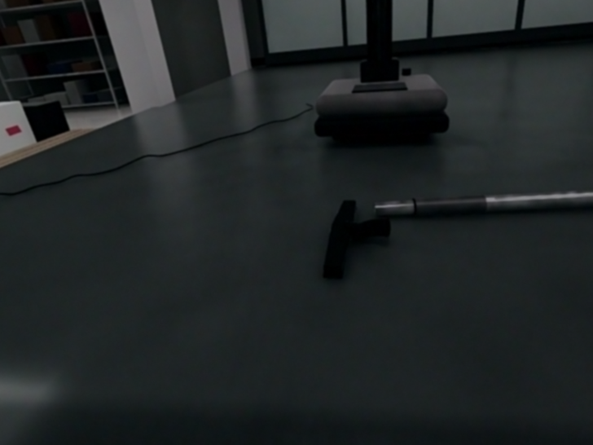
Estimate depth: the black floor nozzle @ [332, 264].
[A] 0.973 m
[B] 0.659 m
B
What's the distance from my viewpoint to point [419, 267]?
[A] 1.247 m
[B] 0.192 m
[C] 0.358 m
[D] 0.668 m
D
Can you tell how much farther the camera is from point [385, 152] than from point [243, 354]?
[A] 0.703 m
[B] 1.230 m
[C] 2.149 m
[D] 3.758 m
A
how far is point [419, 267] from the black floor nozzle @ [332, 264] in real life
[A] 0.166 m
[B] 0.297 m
A
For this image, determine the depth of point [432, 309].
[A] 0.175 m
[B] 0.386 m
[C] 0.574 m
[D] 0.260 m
C
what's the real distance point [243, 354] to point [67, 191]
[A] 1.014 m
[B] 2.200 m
A
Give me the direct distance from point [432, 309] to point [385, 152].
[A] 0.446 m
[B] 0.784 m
B
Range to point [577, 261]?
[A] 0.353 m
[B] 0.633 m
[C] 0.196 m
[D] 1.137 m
B
